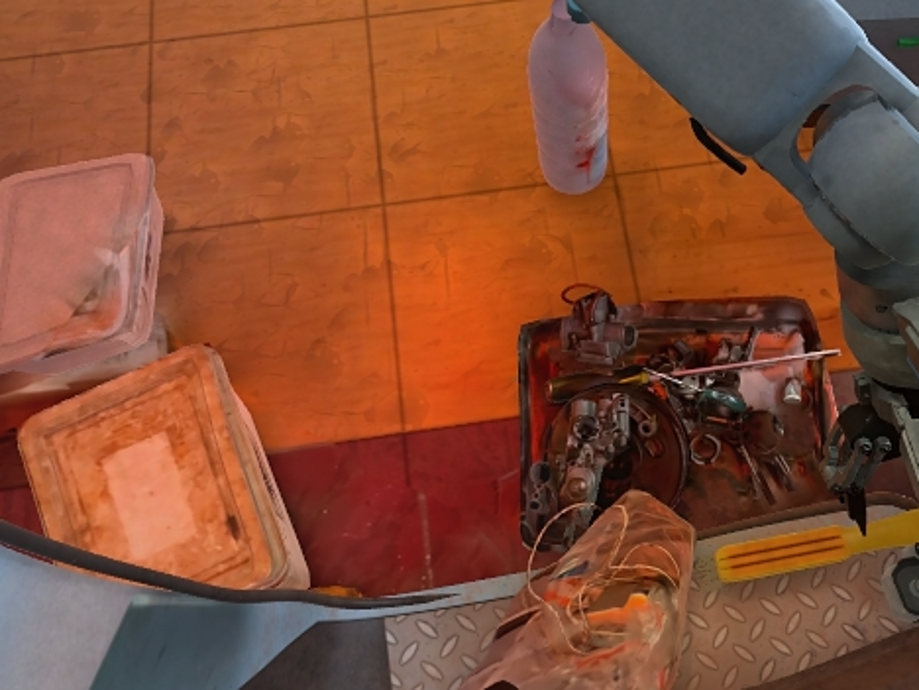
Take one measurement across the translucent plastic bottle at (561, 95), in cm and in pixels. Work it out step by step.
Real span ≈ 8.0 cm
Edge pixels: (530, 99), (606, 91)
Apparent span = √((606 − 530)² + (99 − 91)²) = 76 px
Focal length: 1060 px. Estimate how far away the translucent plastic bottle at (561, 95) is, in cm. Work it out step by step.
Distance = focal length × real span ÷ apparent span = 1060 × 8.0 ÷ 76 = 111.6 cm
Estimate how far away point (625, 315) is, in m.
1.202
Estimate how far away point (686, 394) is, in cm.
117.8
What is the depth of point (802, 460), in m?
1.145
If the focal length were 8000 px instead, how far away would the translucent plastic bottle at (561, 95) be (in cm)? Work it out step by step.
Distance = focal length × real span ÷ apparent span = 8000 × 8.0 ÷ 76 = 842.1 cm
